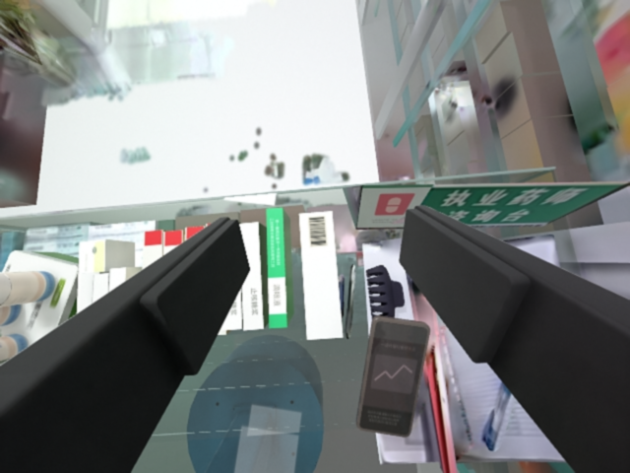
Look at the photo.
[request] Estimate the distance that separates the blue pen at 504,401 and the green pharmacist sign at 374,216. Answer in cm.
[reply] roughly 29.8 cm
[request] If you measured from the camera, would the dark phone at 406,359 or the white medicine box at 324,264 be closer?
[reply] the white medicine box
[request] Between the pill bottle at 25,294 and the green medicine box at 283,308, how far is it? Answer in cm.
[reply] roughly 31.5 cm
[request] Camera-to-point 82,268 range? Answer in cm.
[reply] roughly 26.7 cm
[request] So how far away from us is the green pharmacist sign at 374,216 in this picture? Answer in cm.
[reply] roughly 27.3 cm
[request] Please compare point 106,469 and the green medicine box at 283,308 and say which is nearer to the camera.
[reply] point 106,469
